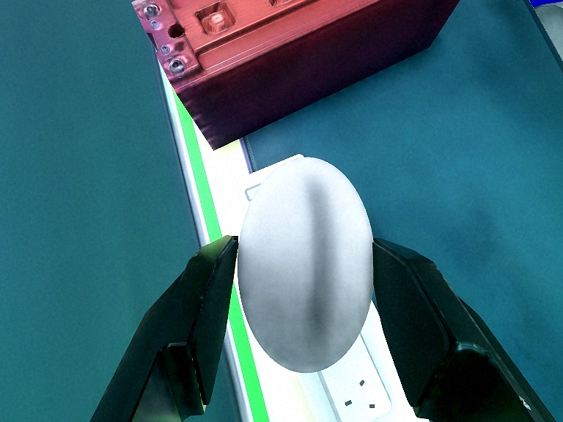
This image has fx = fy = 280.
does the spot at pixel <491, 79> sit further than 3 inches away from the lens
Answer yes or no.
yes
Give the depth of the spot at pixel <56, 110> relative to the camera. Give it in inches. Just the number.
8.2
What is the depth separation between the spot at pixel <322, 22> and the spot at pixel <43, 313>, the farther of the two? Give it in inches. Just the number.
1.6
